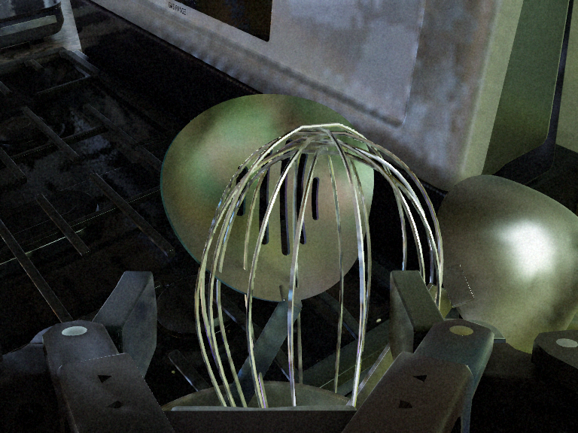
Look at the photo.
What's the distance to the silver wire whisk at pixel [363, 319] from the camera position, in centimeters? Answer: Measured from the camera, the silver wire whisk at pixel [363, 319] is 19.5 centimeters away.
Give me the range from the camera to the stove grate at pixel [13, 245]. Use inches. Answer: Looking through the camera, the stove grate at pixel [13, 245] is about 23.7 inches away.
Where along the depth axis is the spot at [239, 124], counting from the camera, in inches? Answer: Along the camera's viewing axis, the spot at [239, 124] is 11.1 inches out.
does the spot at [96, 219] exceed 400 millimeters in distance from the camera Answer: Yes.
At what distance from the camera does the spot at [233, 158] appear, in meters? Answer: Measured from the camera, the spot at [233, 158] is 0.278 meters away.
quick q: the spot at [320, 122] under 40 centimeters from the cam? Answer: Yes.
